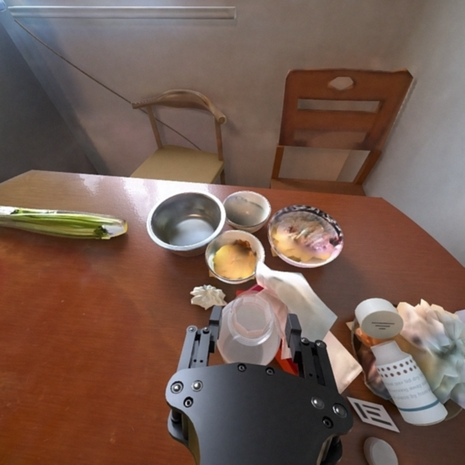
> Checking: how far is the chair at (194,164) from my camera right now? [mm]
1172 mm
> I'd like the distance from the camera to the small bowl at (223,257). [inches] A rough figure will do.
17 in
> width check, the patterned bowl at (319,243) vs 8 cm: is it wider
Yes
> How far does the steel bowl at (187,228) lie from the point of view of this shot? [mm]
512 mm
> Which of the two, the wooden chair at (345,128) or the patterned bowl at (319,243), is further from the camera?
The wooden chair
